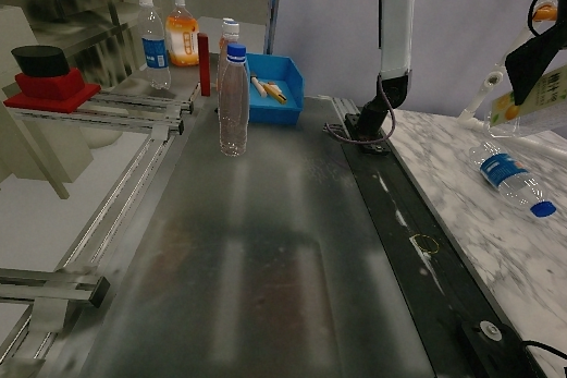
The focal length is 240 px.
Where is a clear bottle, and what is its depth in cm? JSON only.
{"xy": [522, 183], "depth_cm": 48.5}
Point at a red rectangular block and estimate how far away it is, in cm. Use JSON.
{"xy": [201, 39], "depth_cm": 61.7}
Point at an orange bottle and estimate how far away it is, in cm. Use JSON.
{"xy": [181, 39], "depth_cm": 83.2}
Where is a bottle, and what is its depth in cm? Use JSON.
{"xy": [157, 71], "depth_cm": 68.0}
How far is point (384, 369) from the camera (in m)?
0.268
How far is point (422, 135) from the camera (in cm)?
71.3
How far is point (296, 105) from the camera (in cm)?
64.4
